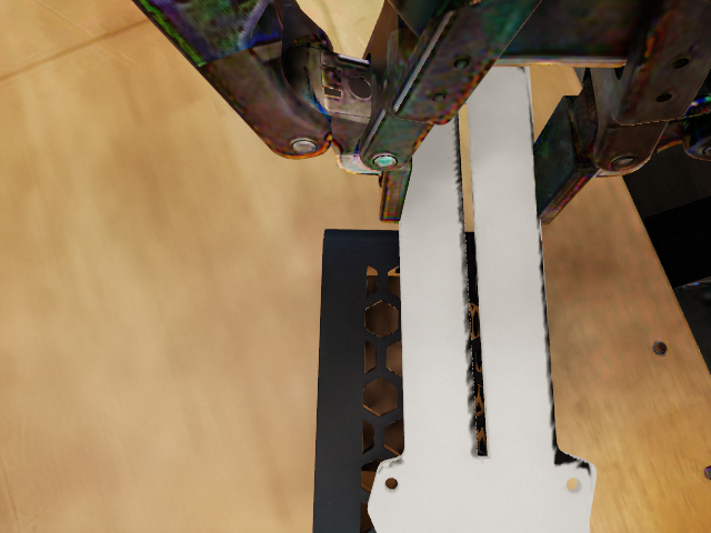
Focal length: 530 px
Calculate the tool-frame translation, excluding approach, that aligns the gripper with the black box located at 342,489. 3.9 cm to the left, then 9.1 cm down
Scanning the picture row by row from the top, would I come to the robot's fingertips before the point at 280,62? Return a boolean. false
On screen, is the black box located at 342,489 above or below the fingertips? below
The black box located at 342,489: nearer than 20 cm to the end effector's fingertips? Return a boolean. true
